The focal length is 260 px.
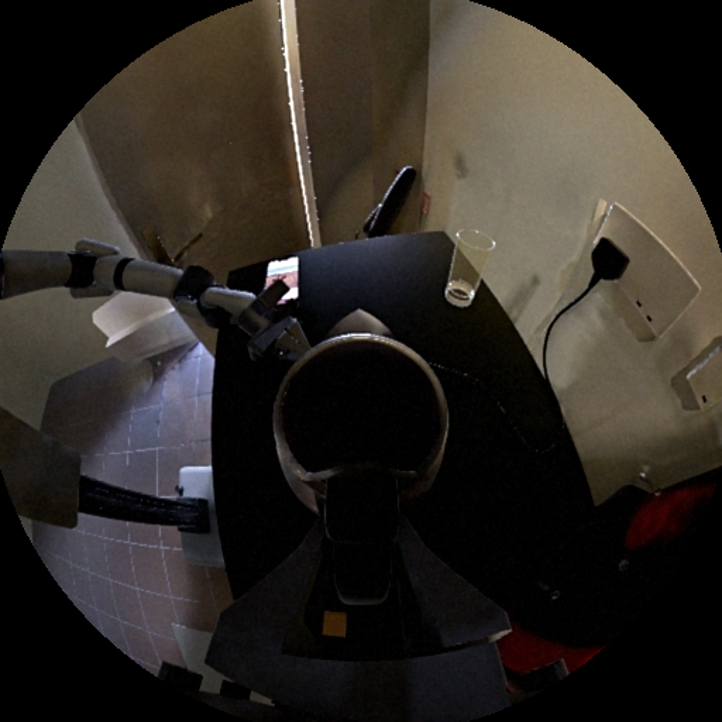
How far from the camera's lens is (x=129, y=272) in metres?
0.301

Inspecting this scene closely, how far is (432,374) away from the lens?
12.3 centimetres

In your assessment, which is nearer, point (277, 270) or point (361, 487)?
point (361, 487)

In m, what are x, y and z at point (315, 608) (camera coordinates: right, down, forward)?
(-0.019, 0.103, 0.072)

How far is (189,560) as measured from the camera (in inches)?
28.11

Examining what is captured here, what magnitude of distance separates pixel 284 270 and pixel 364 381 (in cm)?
50.0

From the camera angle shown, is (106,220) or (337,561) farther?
(106,220)

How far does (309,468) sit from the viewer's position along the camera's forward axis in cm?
10.3

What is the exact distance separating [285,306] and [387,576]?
350mm

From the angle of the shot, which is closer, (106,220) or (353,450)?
(353,450)

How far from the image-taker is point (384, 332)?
5.90 inches

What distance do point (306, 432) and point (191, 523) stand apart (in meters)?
1.036

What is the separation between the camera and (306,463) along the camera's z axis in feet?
0.343

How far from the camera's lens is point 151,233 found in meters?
0.460

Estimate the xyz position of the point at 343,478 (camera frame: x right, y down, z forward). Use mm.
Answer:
(-7, 47, 96)

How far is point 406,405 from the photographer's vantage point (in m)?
0.115

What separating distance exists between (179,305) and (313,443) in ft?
1.223
